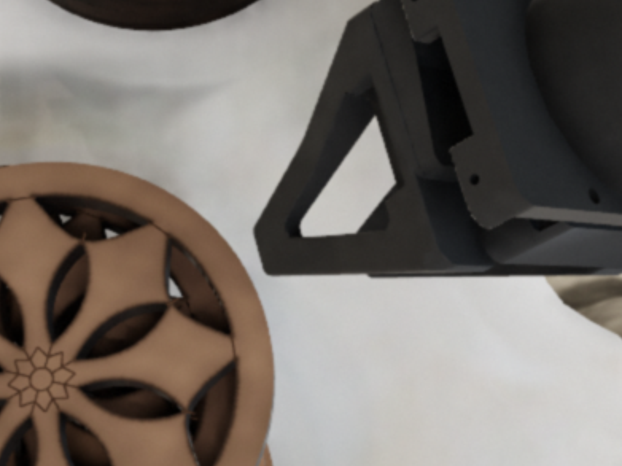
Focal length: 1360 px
(1) So how far is the brown carved wooden disc at (185, 369) from point (551, 233)? In centimetres, please. Round it. Spell it out.
Solution: Fourteen centimetres
(2) Guess how far the brown carved wooden disc at (185, 369) is from the lens. In centimetres, please. Round it. Spell it out.
Solution: Forty centimetres
(3) What's the extra depth of point (309, 96) beyond point (458, 116)? In centimetres, please. Round it. Spell it out.
Solution: Nineteen centimetres
(4) Using depth, how far is point (458, 116) from point (31, 298)? In centimetres, please. Round it. Spell it out.
Solution: Sixteen centimetres
(5) what's the gap in depth from point (503, 96) to point (31, 298)
In centimetres, please. Round it. Spell it out.
Solution: Twelve centimetres
(6) Need the farther of point (551, 233) and point (498, 304) from the camera.
Solution: Point (498, 304)
(7) How much distance separates the camera from point (425, 465)? In centimetres, please. Round it. Spell it out.
Solution: Forty-seven centimetres
